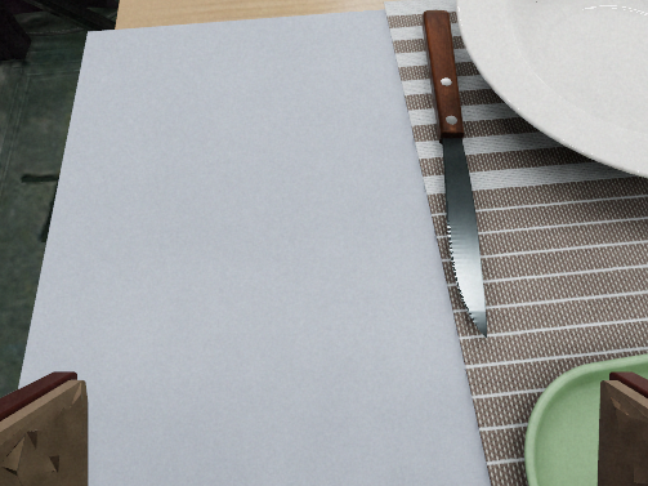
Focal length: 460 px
Which has the larger depth value, the spot at pixel 563,79 or the spot at pixel 643,253?
the spot at pixel 563,79
Which has the larger depth value, the knife at 461,210 or the spot at pixel 594,387?
the knife at 461,210
Which has the larger depth value, the spot at pixel 425,65 or the spot at pixel 573,471?
the spot at pixel 425,65
What's the z-distance of the spot at pixel 445,19 from the camera?
0.278 metres
